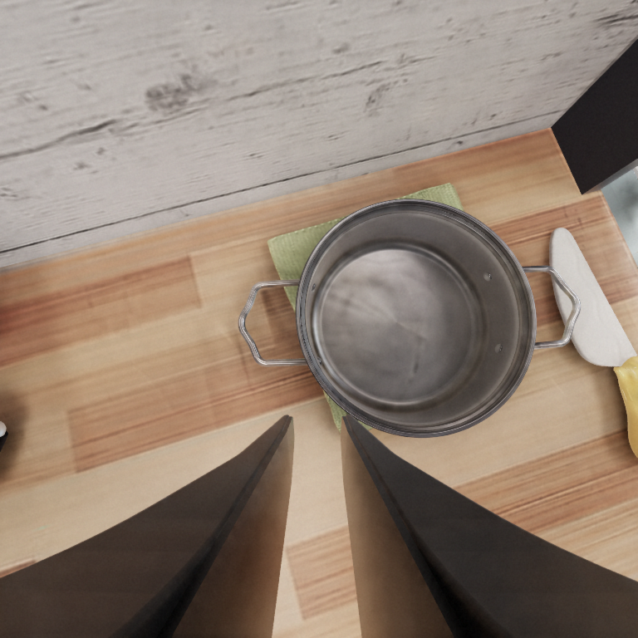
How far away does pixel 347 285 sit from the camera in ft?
0.538

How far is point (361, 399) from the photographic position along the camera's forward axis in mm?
153

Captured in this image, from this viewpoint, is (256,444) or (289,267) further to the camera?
(289,267)

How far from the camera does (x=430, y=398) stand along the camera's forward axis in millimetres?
156

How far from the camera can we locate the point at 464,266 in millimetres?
162

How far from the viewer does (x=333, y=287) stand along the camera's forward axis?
164 mm

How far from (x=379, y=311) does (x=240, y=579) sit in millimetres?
133

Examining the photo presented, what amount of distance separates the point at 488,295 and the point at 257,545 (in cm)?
14.7

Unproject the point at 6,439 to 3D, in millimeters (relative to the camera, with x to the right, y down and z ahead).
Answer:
(-142, 54, 148)

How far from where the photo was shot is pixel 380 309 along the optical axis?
0.533ft

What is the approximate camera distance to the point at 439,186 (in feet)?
0.580

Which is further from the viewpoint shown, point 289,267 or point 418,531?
point 289,267

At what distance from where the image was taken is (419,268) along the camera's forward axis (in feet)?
0.547

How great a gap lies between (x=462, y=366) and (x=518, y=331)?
3.2 cm

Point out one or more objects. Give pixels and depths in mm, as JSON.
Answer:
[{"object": "silver metal pot", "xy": [453, 307], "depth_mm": 164}]

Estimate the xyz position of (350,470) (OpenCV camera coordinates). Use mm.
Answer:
(7, 34, 74)

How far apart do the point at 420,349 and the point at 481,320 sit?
3.4 cm

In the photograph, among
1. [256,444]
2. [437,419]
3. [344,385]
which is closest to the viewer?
[256,444]
